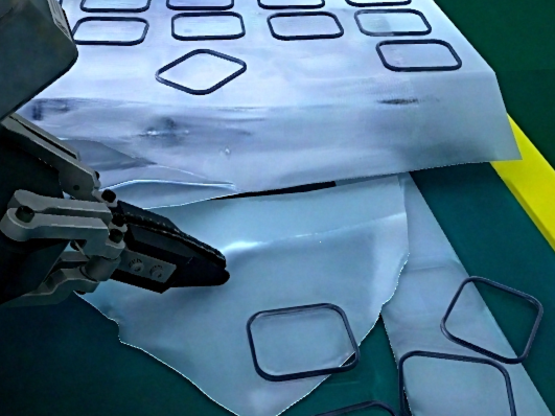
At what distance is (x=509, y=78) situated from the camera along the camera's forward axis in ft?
1.59

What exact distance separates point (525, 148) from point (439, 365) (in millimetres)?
185

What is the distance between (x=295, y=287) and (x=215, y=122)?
0.10 metres

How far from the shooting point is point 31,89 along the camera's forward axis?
0.20 meters

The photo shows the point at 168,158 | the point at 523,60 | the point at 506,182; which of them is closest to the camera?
the point at 168,158

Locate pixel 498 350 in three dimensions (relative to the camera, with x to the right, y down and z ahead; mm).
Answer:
(91, 59, 285)

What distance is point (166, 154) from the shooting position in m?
0.36

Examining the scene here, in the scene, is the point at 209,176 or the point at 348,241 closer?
the point at 348,241

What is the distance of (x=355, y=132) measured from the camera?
362 millimetres

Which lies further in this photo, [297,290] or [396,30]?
[396,30]

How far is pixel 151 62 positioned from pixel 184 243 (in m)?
0.13

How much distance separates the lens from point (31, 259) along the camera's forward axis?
0.21 m

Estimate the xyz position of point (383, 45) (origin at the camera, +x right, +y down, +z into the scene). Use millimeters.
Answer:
(61, -94, 396)

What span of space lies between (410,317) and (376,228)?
0.06 metres

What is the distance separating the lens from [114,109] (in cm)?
34.6

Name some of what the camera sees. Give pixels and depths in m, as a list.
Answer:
- dark frame ring (239, 62): 0.371 m
- white paper strip (412, 312): 0.300 m

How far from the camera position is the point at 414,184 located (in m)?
0.38

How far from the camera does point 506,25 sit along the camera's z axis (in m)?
0.56
